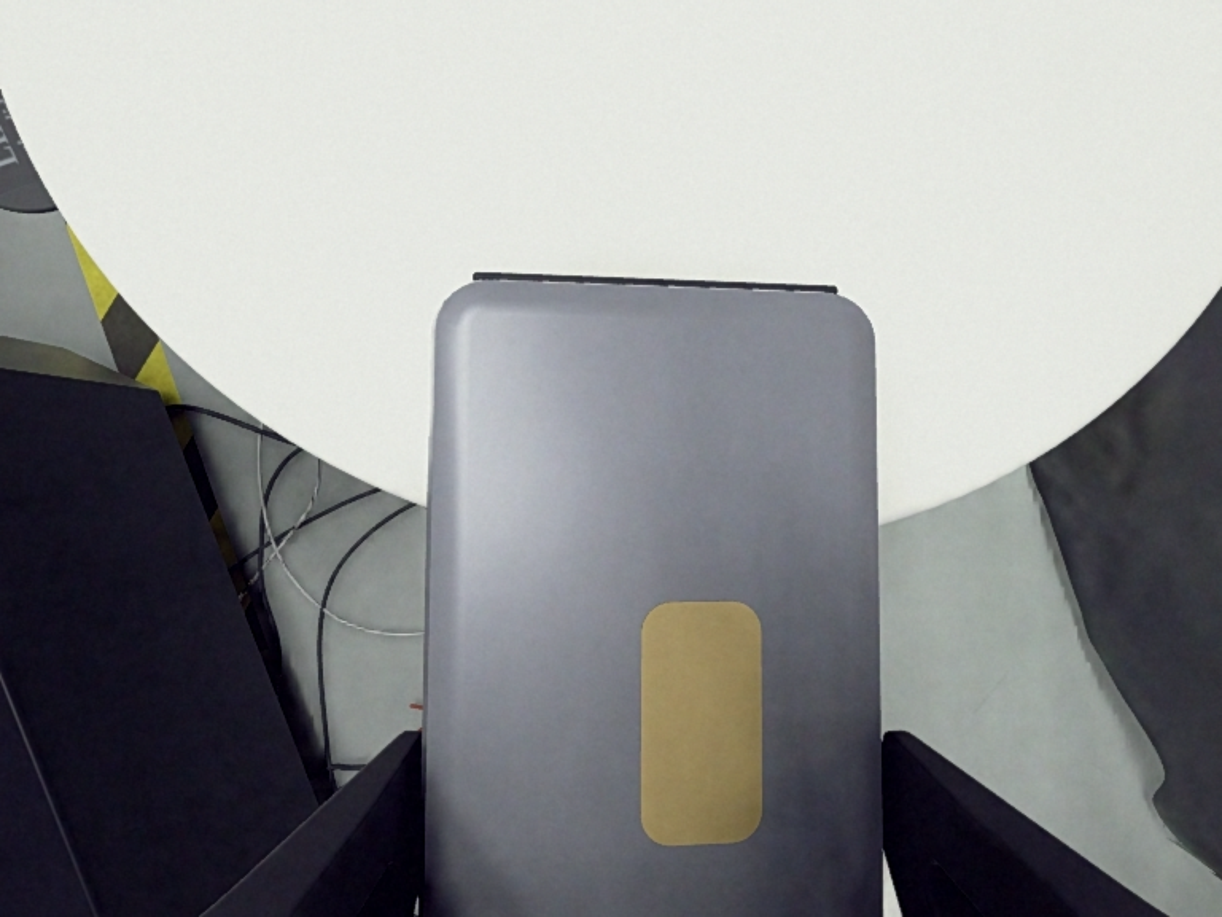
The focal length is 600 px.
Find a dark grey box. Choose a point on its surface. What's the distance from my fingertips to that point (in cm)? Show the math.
Where the fingertips would meet: pixel (653, 763), depth: about 8.6 cm
Dark grey box: pixel (656, 658), depth: about 7.9 cm
Forward = object depth - fingertip depth = 7.9 - 8.6 = -0.7 cm
Right of the fingertips: about 0.0 cm
Down from the fingertips: about -1.7 cm
Distance = sqrt(forward^2 + right^2 + down^2) = sqrt((-0.7)^2 + 0.0^2 + (-1.7)^2) = 1.8 cm
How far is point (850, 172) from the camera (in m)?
0.130
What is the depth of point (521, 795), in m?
0.077
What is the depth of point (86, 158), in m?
0.124
